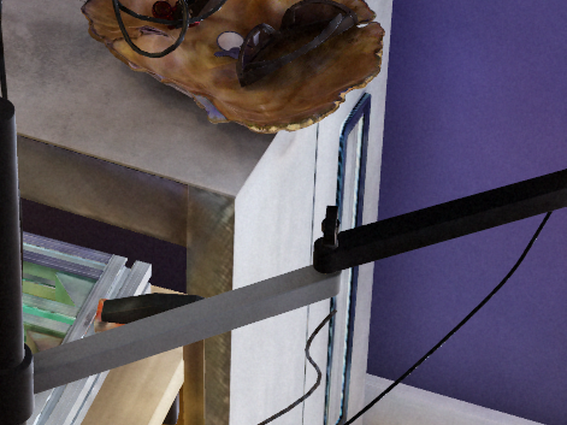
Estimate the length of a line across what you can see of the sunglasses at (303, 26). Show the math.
True span: about 12.7 cm
Edge pixels: (236, 65), (343, 3)
Apparent span = sqrt((343 - 236)^2 + (65 - 3)^2) = 124 px
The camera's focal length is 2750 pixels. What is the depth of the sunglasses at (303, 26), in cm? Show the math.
Distance from the camera = focal length * true span / apparent span = 2750 * 12.7 / 124 = 281.7 cm
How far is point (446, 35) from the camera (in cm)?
304.9
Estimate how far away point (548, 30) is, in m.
2.991
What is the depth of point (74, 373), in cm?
204.4
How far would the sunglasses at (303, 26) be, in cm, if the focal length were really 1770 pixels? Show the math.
Distance from the camera = focal length * true span / apparent span = 1770 * 12.7 / 124 = 181.3 cm
